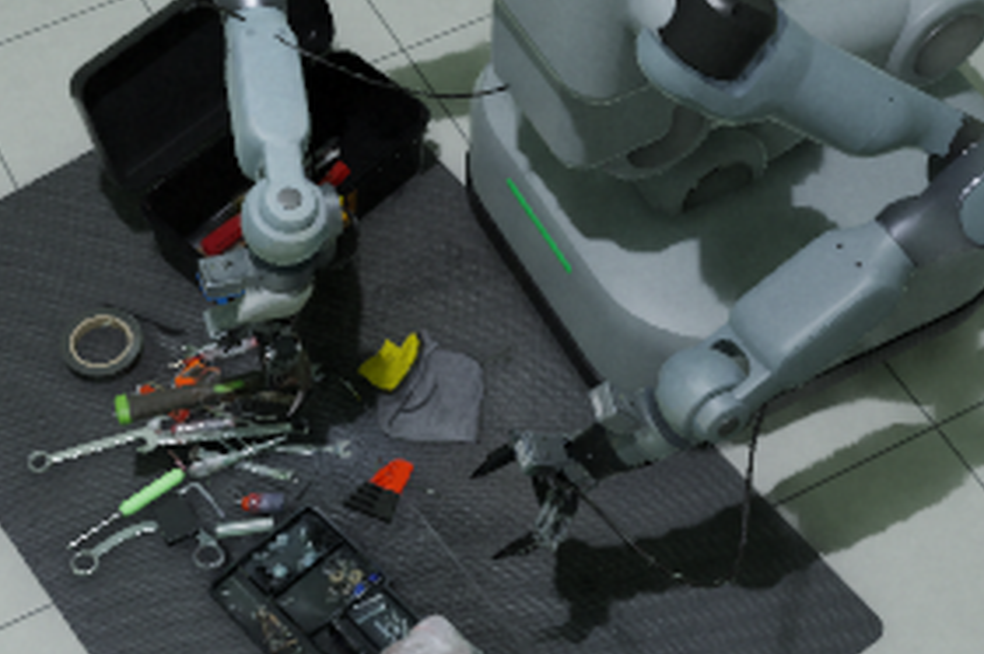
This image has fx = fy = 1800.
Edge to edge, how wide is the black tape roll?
0.4 ft
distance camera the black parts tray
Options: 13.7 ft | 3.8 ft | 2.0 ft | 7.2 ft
7.2 ft
